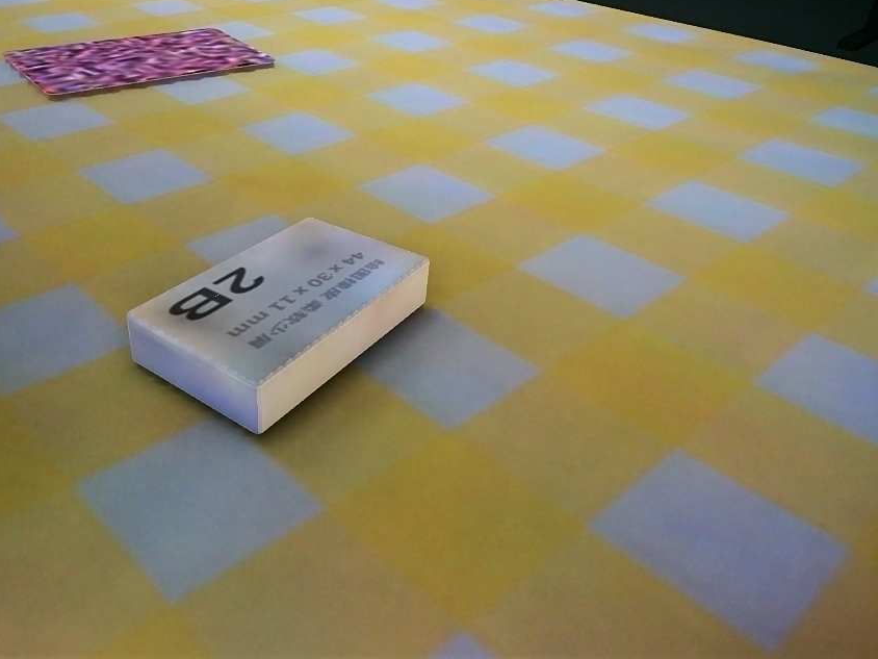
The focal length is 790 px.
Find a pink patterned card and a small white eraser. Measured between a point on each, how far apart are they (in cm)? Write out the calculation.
Pink patterned card: pixel (127, 57), depth ≈ 30.0 cm
Small white eraser: pixel (234, 359), depth ≈ 13.0 cm
Difference in the image plane ≈ 12.5 cm
Depth difference = 30.0 - 13.0 = 17.0 cm
Straight-line distance = sqrt(difference in the image plane^2 + depth difference^2) = sqrt(12.5^2 + 17.0^2) = 21.1 cm
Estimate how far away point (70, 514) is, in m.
0.117
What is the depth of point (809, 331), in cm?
16.4
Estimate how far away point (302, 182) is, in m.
0.217
